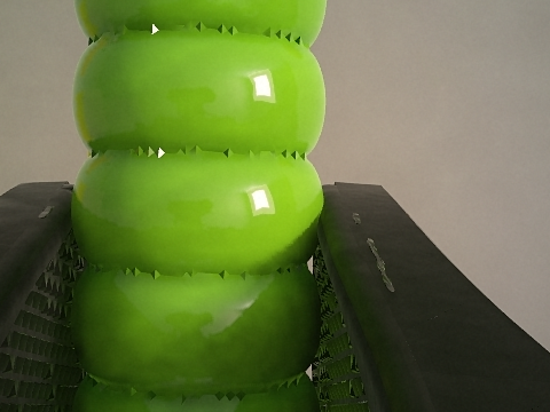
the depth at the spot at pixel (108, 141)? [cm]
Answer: ~7 cm
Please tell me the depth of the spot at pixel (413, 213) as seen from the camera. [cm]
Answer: ~19 cm
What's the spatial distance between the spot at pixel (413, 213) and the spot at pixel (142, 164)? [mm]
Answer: ~127 mm
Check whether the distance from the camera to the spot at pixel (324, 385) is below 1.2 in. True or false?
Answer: False
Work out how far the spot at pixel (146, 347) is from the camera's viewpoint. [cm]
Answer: ~7 cm
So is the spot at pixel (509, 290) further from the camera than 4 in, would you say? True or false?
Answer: True
